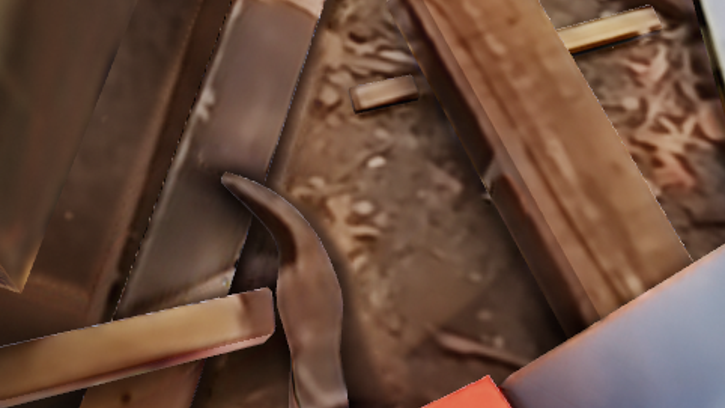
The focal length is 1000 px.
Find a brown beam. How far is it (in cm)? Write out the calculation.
Pixel: (476, 56)
Edges: (474, 167), (595, 95)
Apparent size = sqrt((595 - 474)^2 + (167 - 95)^2) = 141 px
Actual size ≈ 7.3 cm
Distance from the camera = focal length * actual size / apparent size = 1000 * 7.3 / 141 = 51.8 cm
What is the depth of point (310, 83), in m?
0.565
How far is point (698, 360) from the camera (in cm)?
46.8
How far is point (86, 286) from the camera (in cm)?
51.1
